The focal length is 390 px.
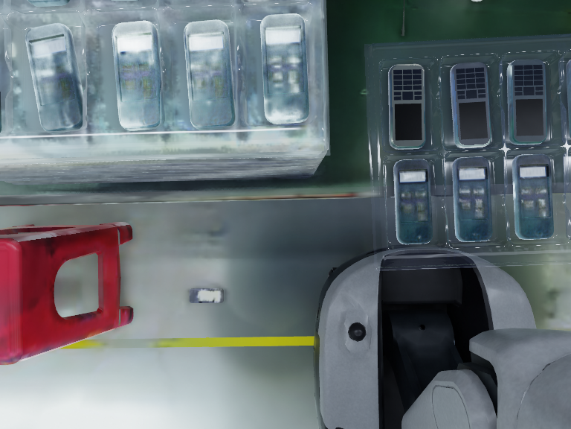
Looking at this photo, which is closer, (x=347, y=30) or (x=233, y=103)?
(x=233, y=103)

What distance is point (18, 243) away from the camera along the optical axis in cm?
94.2

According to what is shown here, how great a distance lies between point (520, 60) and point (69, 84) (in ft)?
2.061

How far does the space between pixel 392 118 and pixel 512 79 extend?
0.189 meters

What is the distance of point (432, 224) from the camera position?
22.92 inches

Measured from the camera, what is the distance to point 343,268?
1168 millimetres

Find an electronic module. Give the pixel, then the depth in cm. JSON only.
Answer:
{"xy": [203, 42], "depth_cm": 46.0}

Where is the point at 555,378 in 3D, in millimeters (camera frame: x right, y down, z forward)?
(314, 191, 452)

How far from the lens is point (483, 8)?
23.64 inches

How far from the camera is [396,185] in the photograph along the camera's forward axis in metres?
0.583

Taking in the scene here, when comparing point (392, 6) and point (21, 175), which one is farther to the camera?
point (392, 6)

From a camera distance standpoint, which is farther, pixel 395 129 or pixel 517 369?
pixel 395 129

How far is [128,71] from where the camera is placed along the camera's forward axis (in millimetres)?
460

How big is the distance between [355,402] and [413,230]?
65.5cm

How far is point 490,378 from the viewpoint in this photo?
21.85 inches

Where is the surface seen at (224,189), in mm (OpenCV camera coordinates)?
(-94, -39, 604)

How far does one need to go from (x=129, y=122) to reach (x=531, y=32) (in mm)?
607

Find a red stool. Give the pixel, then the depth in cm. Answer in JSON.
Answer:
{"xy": [30, 260], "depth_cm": 96.5}

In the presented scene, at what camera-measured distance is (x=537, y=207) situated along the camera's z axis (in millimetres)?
581
